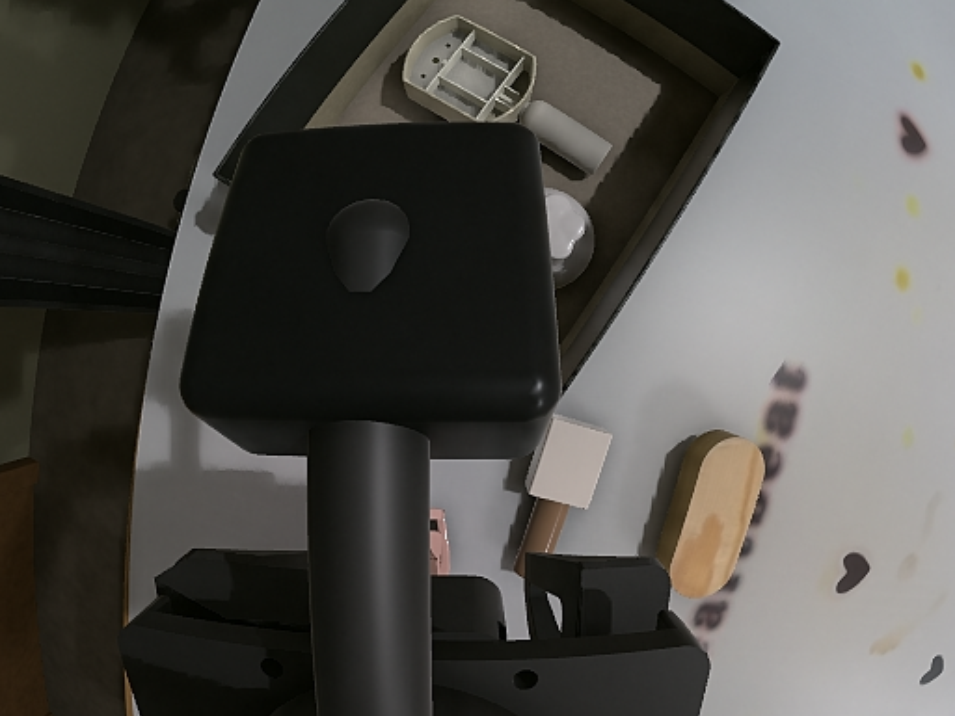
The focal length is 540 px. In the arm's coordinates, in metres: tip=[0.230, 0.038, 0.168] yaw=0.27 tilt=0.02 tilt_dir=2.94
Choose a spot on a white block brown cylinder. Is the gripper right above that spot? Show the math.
White block brown cylinder: pixel (579, 456)
Going straight down, the gripper lands at: (449, 495)
Offset right in the image ≈ 0.061 m
Offset up in the image ≈ 0.025 m
Image right, in the arm's axes = (cos(yaw), sin(yaw)) = (cos(0.27), sin(0.27)) = (0.964, 0.267)
Image up, in the arm's axes = (-sin(yaw), cos(yaw)) = (-0.267, 0.964)
Move = offset right × image right + offset up × image up = 0.061 × (0.964, 0.267) + 0.025 × (-0.267, 0.964) = (0.052, 0.040) m
New position = tip + move = (0.230, 0.038) + (0.052, 0.040) = (0.282, 0.078) m
Distance to move = √(0.052² + 0.040²) = 0.066 m
Lined up (within 0.02 m)? 0.066 ≥ 0.02, so no
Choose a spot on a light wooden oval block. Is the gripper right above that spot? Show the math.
Light wooden oval block: pixel (713, 527)
Going straight down, the gripper lands at: (449, 495)
Offset right in the image ≈ 0.131 m
Offset up in the image ≈ -0.013 m
Image right, in the arm's axes = (cos(yaw), sin(yaw)) = (cos(0.27), sin(0.27)) = (0.964, 0.267)
Image up, in the arm's axes = (-sin(yaw), cos(yaw)) = (-0.267, 0.964)
Move = offset right × image right + offset up × image up = 0.131 × (0.964, 0.267) + (-0.013) × (-0.267, 0.964) = (0.130, 0.022) m
New position = tip + move = (0.230, 0.038) + (0.130, 0.022) = (0.360, 0.060) m
Distance to move = √(0.130² + 0.022²) = 0.132 m
Lined up (within 0.02 m)? 0.132 ≥ 0.02, so no
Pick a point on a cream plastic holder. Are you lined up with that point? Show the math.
Cream plastic holder: pixel (479, 82)
Going straight down, the gripper lands at: (449, 495)
Offset right in the image ≈ 0.014 m
Offset up in the image ≈ 0.206 m
Image right, in the arm's axes = (cos(yaw), sin(yaw)) = (cos(0.27), sin(0.27)) = (0.964, 0.267)
Image up, in the arm's axes = (-sin(yaw), cos(yaw)) = (-0.267, 0.964)
Move = offset right × image right + offset up × image up = 0.014 × (0.964, 0.267) + 0.206 × (-0.267, 0.964) = (-0.042, 0.202) m
New position = tip + move = (0.230, 0.038) + (-0.042, 0.202) = (0.188, 0.240) m
Distance to move = √((-0.042)² + 0.202²) = 0.206 m
Lined up (within 0.02 m)? 0.206 ≥ 0.02, so no
